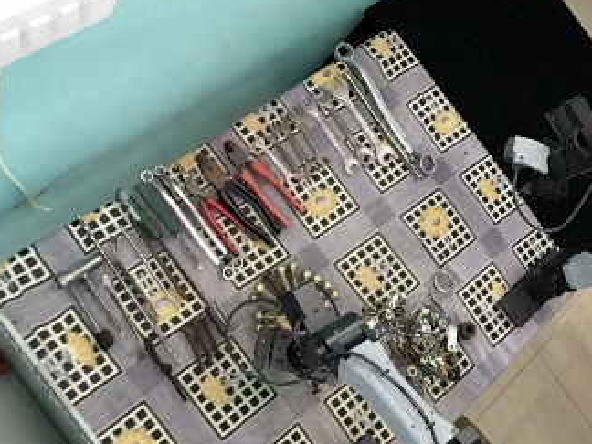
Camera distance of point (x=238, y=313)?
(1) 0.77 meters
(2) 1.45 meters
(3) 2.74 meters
2
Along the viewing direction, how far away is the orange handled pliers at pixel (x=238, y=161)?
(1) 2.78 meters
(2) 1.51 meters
2
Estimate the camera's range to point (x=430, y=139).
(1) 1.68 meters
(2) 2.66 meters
1
